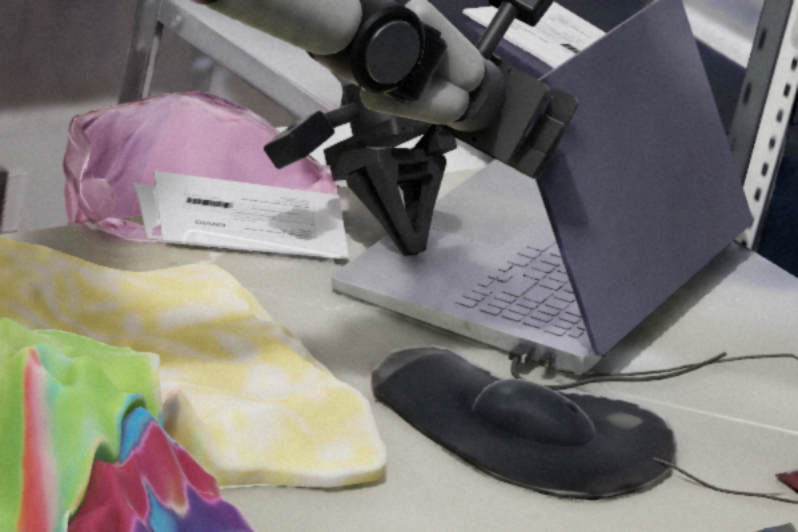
Depth estimate for the black mouse at (500, 403), please. Give it in metres. Reply in plain English.

Roughly 2.61 m from the viewpoint.

I'd like the real length of the black mouse at (500, 403), please. Give it in metres. Reply in plain English.

0.09 m, roughly.

